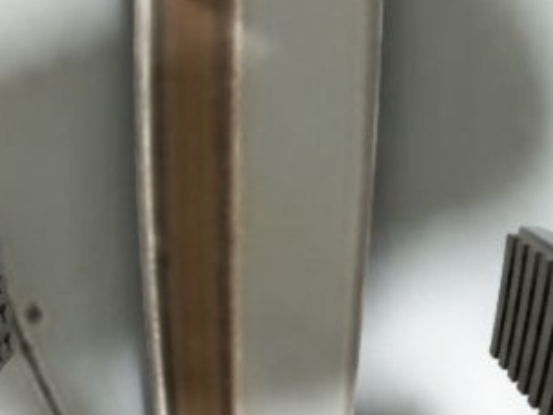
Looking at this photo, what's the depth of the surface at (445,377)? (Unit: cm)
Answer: Somewhere near 14.7cm.
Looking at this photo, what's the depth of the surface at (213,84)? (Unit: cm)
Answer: Somewhere near 11.1cm.
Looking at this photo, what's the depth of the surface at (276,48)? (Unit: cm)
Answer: Somewhere near 10.8cm.
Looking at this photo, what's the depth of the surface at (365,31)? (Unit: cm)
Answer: Somewhere near 10.8cm.
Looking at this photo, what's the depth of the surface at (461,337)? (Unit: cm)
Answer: Somewhere near 14.4cm.
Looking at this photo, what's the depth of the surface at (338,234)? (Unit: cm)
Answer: Somewhere near 11.6cm.
